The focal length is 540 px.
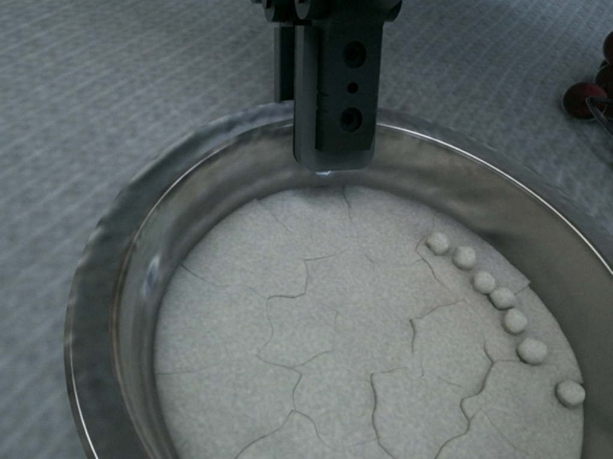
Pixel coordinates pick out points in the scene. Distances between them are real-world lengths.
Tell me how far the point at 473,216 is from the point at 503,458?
2.82 inches

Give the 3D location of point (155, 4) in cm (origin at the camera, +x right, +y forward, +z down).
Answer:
(-6.6, 23.9, -9.9)

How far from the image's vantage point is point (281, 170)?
0.159m

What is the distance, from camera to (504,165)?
159 mm

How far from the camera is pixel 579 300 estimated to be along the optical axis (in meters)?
0.147

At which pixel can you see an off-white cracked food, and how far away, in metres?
(372, 324), 0.137 metres

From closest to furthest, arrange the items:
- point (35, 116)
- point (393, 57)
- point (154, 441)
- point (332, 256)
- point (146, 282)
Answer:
1. point (154, 441)
2. point (146, 282)
3. point (332, 256)
4. point (35, 116)
5. point (393, 57)

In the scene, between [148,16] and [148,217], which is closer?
[148,217]

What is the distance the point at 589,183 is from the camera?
0.225m

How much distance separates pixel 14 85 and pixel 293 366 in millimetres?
142

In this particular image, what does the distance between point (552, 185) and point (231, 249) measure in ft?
0.307

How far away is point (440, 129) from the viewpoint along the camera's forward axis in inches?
6.43

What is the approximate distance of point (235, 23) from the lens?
0.798 feet

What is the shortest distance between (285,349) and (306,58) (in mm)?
72

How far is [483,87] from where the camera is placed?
10.02 inches

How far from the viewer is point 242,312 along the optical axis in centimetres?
13.2

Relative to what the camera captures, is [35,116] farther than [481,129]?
No

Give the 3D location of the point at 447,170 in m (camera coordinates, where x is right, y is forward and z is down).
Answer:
(0.043, 0.164, -0.018)
